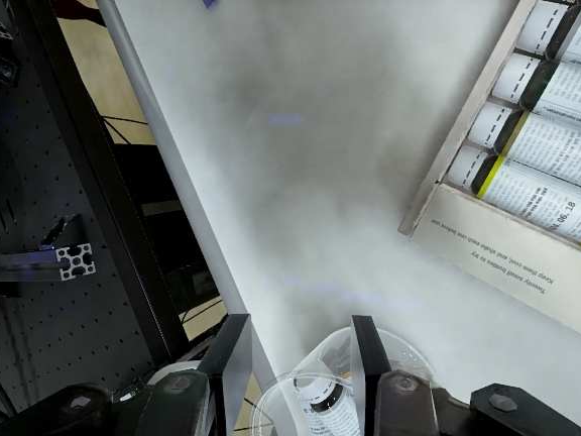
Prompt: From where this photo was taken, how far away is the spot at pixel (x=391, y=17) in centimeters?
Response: Roughly 20.8 cm.

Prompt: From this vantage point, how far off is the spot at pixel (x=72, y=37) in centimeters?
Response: Looks like 159.9 cm.

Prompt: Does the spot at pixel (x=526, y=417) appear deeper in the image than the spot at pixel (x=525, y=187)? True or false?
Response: false

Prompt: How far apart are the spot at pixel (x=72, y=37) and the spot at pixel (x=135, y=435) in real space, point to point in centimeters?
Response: It comes to 198.1 cm.

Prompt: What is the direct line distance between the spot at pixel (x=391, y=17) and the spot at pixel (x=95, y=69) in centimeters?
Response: Around 169.1 cm.

